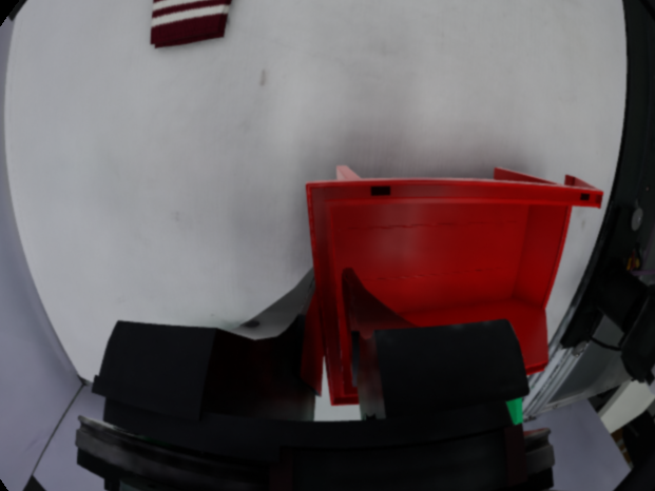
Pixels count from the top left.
Tell me how far into the scene the brown socks at <204, 37> sits, measured from the camera. Measure in cm.
15.0
How far into the scene is the spot at pixel <493, 114>, counting from the camera? Measure in cm.
17.2
The spot at pixel <220, 243> vs the spot at pixel <455, 41>: is the first one farther from the camera?
yes
